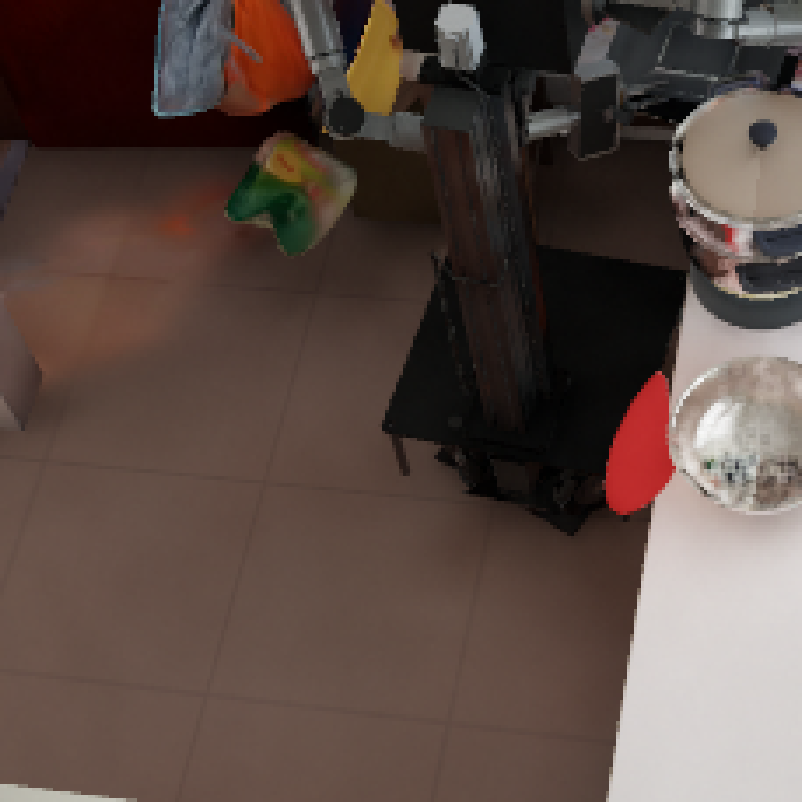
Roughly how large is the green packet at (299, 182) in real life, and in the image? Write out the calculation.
True size ≈ 19.5 cm
Endpoints: (272, 227), (320, 150)
Size in the image = sqrt((320 - 272)^2 + (227 - 150)^2) = 91 px
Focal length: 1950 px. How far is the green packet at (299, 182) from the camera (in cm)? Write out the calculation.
Distance from the camera = focal length * true size / size in the image = 1950 * 19.5 / 91 = 417.9 cm
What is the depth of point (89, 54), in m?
4.372
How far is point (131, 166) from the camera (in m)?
4.637
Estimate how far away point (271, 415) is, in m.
4.242
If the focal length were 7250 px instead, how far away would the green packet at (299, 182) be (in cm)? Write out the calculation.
Distance from the camera = focal length * true size / size in the image = 7250 * 19.5 / 91 = 1553.6 cm
